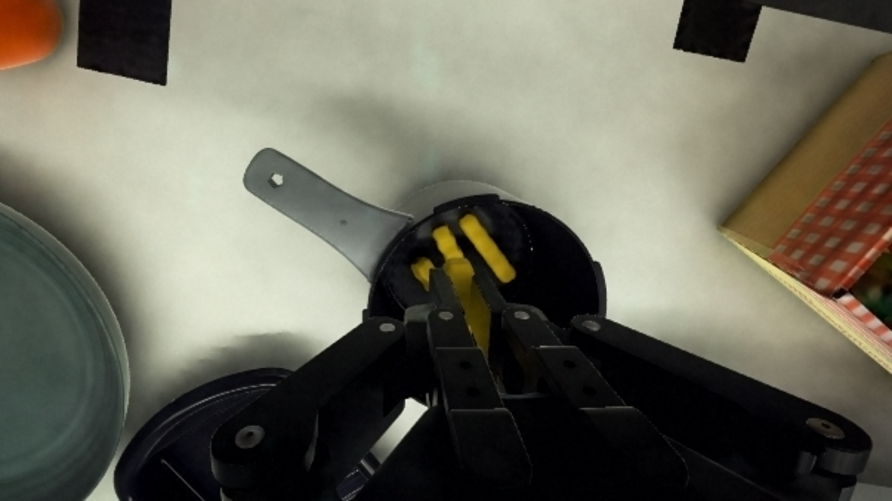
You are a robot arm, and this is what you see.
The planar move that aligns the end effector with the checkered container at 839,179 is 213 mm right and 34 mm up.
The approach-axis offset between the TCP and the checkered container at 839,179 is 56 mm.
Laterally, the yellow potato chip at 496,260 lies away from the gripper tips by 42 mm right.
